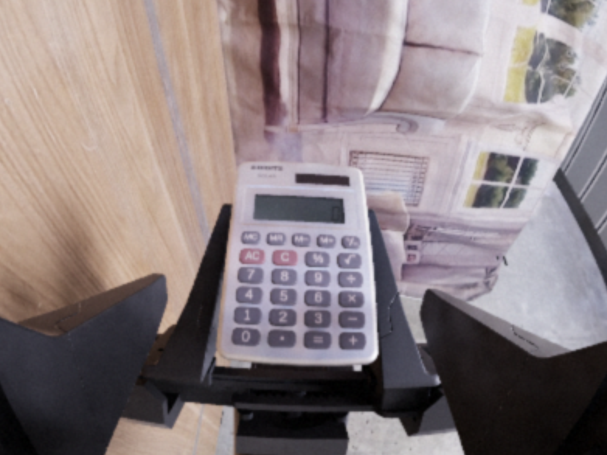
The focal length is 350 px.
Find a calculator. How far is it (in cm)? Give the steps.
Location: (286, 305)
Edges: (225, 259), (372, 268)
Size in pixels = √((372 − 225)² + (268 − 259)²) = 147 px
Real size ≈ 5.6 cm
Distance from the camera = focal length × real size ÷ size in pixels = 350 × 5.6 ÷ 147 = 13.3 cm
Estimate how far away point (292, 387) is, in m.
0.15
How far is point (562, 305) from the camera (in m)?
0.94
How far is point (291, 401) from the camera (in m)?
0.14
